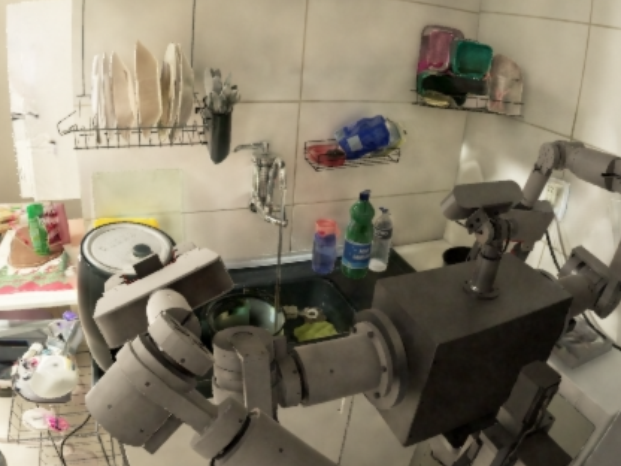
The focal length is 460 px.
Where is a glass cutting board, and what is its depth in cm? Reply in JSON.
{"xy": [161, 202], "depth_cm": 126.6}
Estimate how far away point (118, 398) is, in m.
0.313
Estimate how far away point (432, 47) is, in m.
1.407
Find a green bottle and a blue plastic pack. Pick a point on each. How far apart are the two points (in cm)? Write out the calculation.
Green bottle: pixel (360, 250), depth ≈ 141.8 cm
Blue plastic pack: pixel (359, 135), depth ≈ 133.6 cm
Difference across the image ≈ 35.4 cm
Depth difference = 141.8 - 133.6 = 8.2 cm
Distance = sqrt(difference across the image^2 + depth difference^2) = sqrt(35.4^2 + 8.2^2) = 36.3 cm
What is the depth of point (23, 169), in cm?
132.4
